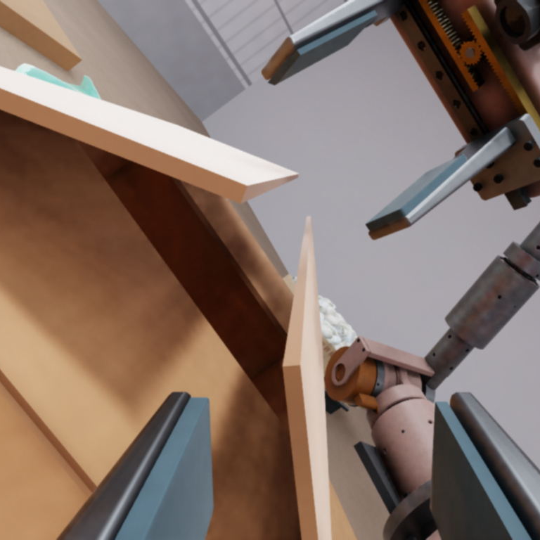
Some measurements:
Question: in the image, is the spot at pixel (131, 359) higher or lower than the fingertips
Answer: higher

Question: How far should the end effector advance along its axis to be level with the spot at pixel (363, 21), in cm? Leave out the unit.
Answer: 11.3

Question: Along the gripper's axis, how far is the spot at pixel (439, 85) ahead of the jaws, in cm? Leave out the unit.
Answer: 16.0

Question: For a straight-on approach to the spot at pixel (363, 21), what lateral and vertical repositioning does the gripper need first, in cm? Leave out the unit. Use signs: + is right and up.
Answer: (1.8, 10.2)

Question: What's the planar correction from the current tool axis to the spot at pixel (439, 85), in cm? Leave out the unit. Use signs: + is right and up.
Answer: (5.7, 8.8)

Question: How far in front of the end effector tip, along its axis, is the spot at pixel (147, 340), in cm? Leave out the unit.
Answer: 5.5

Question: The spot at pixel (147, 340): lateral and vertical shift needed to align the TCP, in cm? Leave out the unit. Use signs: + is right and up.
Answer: (-4.8, 0.2)

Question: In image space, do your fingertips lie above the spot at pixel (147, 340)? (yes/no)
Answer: no

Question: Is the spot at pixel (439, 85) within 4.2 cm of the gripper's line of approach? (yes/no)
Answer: no

